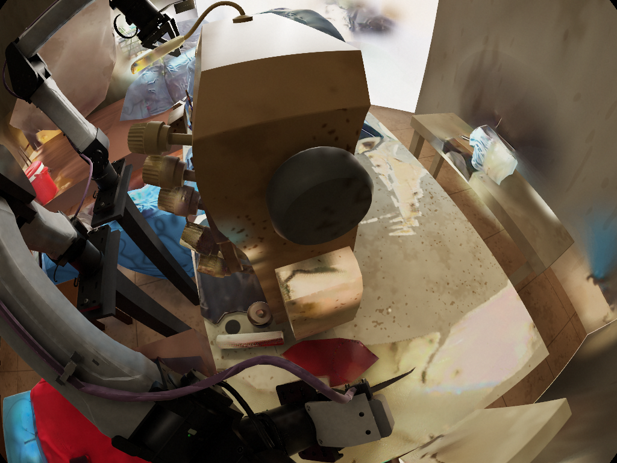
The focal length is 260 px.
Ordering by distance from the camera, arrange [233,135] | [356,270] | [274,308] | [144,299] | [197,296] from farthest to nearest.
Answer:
[197,296]
[144,299]
[274,308]
[356,270]
[233,135]

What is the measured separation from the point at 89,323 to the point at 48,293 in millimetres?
41

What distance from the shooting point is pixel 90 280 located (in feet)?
1.265

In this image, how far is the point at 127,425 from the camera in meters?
0.107

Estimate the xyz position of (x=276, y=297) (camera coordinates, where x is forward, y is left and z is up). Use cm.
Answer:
(31.7, 3.9, -8.2)

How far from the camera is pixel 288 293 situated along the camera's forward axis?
0.258m

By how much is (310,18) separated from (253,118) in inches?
24.66

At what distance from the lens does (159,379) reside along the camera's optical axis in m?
0.140

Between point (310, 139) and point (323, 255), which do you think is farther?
point (323, 255)

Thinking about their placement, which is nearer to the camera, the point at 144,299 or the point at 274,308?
the point at 274,308

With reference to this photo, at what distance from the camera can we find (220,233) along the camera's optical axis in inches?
8.81

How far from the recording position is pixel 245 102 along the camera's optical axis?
0.454ft

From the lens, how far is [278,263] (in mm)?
263

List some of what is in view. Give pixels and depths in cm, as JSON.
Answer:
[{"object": "dark grey disc", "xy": [297, 188], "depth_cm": 15.1}, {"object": "sewing machine tension knob", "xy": [158, 133], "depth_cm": 17.5}, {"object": "crumpled cloth", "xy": [490, 160], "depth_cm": 89.4}, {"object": "brown sewing machine", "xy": [273, 84], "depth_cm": 14.2}]

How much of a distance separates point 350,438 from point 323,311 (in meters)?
0.142

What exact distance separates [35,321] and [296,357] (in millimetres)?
334

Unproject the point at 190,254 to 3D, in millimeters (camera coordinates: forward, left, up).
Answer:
(1038, 505, -96)

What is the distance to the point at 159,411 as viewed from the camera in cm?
13.2
